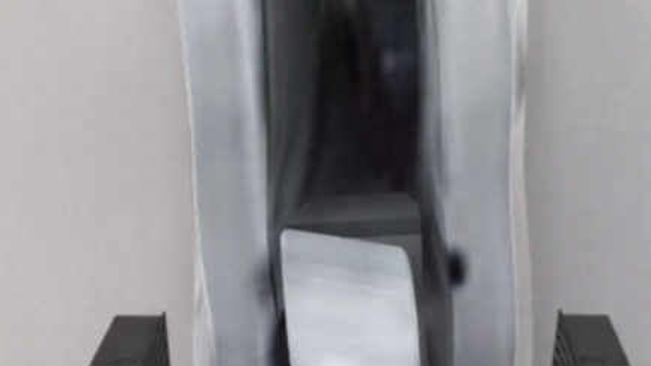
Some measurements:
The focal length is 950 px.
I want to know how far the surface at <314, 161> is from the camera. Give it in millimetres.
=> 211 mm
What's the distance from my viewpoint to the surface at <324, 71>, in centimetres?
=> 21.2 cm
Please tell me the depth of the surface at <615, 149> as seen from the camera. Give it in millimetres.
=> 237 mm
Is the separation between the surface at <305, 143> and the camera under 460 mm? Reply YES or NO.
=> YES
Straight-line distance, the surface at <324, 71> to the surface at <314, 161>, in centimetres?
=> 2.0 cm
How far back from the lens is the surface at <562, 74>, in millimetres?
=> 236 mm
